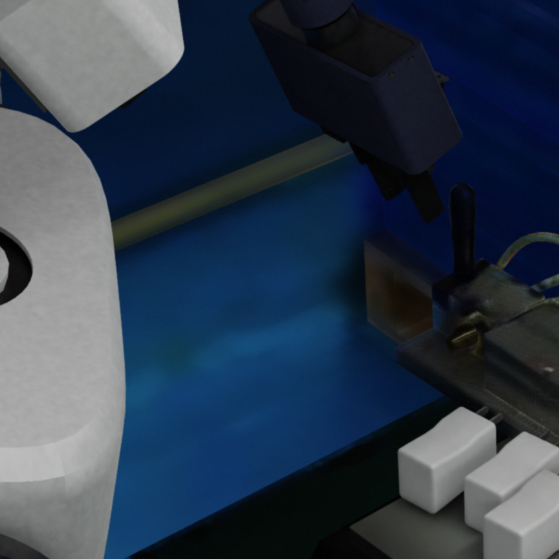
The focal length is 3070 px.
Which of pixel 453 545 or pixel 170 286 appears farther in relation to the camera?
pixel 170 286

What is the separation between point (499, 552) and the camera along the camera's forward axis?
1959mm

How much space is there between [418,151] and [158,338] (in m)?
1.866

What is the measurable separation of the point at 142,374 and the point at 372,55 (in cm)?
183.3

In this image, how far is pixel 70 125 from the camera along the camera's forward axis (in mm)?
1410

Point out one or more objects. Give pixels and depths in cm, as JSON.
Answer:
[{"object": "black lever", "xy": [464, 235], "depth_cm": 214.7}]

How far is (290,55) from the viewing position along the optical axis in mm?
2049

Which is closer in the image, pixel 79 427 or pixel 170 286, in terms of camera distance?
pixel 79 427

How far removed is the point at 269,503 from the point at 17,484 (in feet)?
2.675

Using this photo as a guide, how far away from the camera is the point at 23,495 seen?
4.546 feet

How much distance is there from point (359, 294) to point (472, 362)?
176.4cm

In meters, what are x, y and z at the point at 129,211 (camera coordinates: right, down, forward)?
(-0.200, -0.091, 4.092)

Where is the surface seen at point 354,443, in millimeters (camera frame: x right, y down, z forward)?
(55, 120, 2241)

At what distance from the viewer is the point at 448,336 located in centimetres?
213.5

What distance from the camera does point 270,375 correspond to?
3.769 metres

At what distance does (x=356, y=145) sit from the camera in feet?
6.764

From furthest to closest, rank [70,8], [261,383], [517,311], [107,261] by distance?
[261,383], [517,311], [107,261], [70,8]

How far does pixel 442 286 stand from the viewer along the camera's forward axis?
2157mm
